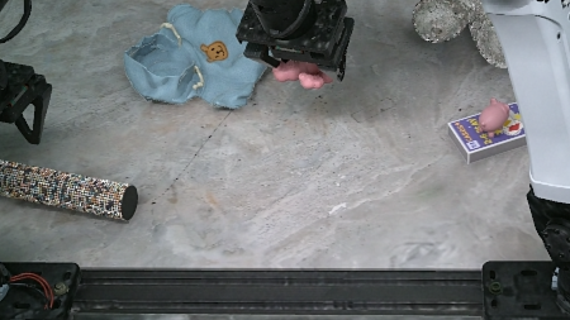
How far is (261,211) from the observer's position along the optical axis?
100.0cm

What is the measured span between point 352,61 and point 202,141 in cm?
22.3

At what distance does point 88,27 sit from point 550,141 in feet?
2.48

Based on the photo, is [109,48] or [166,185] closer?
[166,185]

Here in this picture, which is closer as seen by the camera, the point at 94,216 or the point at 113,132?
the point at 94,216

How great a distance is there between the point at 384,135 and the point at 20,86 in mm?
398

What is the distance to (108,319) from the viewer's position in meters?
0.92

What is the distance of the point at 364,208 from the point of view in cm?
98.6

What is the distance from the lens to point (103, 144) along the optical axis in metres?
1.11

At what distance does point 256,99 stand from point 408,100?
0.19m

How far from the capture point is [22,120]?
3.350 feet

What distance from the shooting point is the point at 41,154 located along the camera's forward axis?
1.11 metres

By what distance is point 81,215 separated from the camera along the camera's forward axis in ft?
3.37

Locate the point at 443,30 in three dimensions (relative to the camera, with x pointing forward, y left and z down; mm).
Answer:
(1100, -191, -155)

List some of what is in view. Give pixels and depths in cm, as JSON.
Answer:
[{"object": "speckled cylinder", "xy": [117, 205], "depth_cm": 98.7}, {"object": "light blue hooded jacket", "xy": [194, 60], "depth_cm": 118.7}]

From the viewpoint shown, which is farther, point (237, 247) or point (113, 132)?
point (113, 132)

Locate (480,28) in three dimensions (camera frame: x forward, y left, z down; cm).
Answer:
(110.4, -23.7, -16.0)

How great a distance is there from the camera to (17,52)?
125.7 cm
